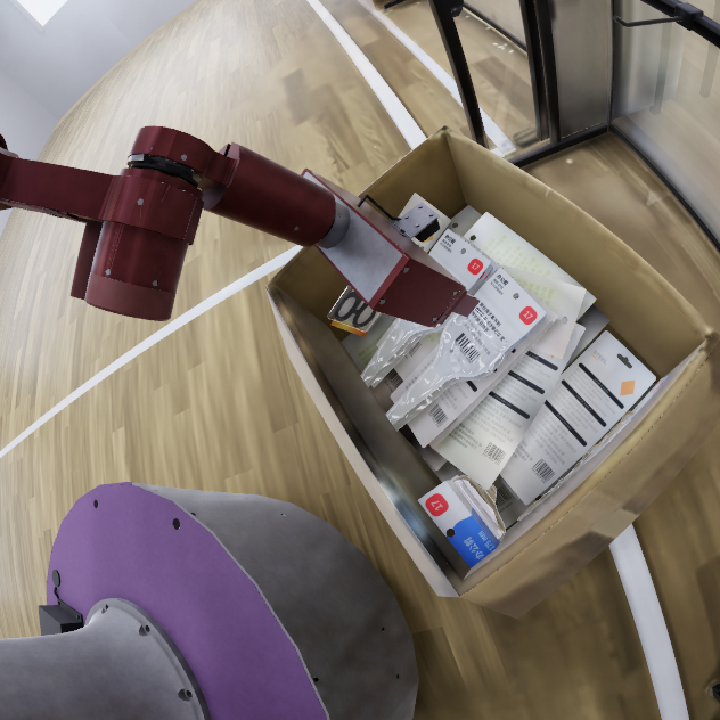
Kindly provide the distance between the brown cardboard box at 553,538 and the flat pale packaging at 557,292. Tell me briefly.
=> They're about 268 mm apart.
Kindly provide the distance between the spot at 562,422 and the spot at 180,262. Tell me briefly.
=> They're about 411 mm apart.
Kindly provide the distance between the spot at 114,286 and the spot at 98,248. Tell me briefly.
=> They're about 26 mm apart.
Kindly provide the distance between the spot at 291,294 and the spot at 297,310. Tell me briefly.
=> They're about 26 mm apart.
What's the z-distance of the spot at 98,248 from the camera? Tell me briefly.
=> That's 180 mm.
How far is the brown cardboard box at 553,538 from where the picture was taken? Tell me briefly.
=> About 273 mm from the camera.
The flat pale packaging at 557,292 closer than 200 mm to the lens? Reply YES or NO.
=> NO
